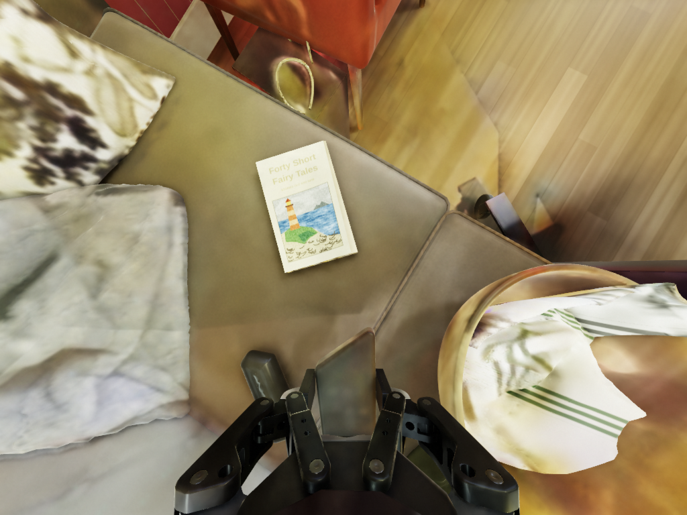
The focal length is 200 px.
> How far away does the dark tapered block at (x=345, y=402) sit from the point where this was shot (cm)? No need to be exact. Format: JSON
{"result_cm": 17}
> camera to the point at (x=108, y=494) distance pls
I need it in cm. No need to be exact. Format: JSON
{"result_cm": 27}
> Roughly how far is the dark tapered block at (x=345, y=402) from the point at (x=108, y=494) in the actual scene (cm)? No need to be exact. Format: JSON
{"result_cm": 39}
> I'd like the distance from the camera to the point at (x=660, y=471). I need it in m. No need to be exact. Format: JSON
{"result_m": 0.22}
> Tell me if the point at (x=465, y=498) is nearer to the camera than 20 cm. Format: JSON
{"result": true}
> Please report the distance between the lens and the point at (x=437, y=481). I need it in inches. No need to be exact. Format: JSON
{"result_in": 12}
